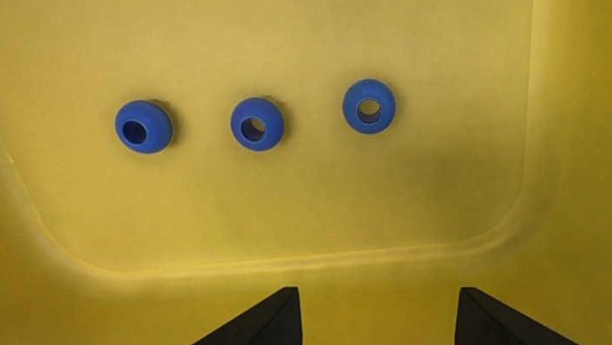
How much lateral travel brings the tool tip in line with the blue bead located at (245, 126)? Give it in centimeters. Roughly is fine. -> 5 centimeters left
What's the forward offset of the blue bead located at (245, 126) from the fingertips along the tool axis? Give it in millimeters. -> 83 millimeters
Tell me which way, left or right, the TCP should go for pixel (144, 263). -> Left
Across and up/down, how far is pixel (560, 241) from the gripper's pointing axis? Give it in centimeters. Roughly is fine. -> 7 centimeters right / 2 centimeters down
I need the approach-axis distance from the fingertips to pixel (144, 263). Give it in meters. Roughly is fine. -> 0.09 meters
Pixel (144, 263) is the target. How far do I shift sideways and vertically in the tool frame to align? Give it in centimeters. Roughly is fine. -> 10 centimeters left / 5 centimeters down
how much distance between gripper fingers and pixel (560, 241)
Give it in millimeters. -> 100 millimeters
